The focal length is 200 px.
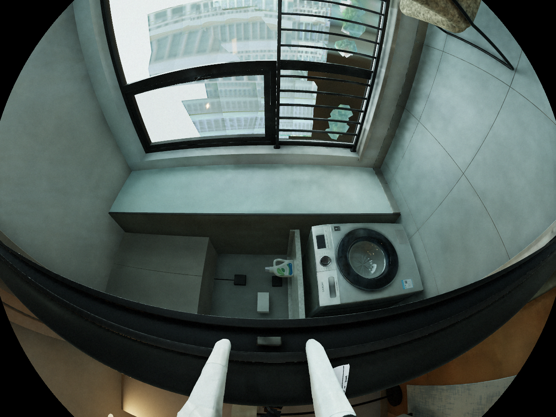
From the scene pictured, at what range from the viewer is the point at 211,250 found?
6.133 ft

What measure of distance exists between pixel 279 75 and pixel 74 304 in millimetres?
1644

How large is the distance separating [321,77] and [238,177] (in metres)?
1.12

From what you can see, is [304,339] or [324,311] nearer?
[304,339]

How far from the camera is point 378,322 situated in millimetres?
153

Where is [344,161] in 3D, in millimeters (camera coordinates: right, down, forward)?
(659, -462, 1875)

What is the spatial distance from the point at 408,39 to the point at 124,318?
75.21 inches

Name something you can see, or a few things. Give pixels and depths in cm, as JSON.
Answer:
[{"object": "long black bar", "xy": [165, 331], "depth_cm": 14.3}, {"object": "washing machine", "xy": [369, 261], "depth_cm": 124.6}, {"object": "white detergent bottle", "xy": [286, 272], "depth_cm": 168.3}]

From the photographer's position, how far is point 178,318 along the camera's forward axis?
0.14 m

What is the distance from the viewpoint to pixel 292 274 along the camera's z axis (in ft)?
5.49

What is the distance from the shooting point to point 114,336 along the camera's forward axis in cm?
12.5

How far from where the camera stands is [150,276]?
1.49 metres

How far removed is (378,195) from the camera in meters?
1.69

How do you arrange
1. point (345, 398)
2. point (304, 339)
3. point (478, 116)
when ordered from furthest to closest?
1. point (478, 116)
2. point (304, 339)
3. point (345, 398)

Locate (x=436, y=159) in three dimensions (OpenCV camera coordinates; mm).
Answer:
(1097, -341, 1056)

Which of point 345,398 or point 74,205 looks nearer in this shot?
point 345,398

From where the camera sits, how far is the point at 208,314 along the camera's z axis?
1621 mm

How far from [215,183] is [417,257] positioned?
1819mm
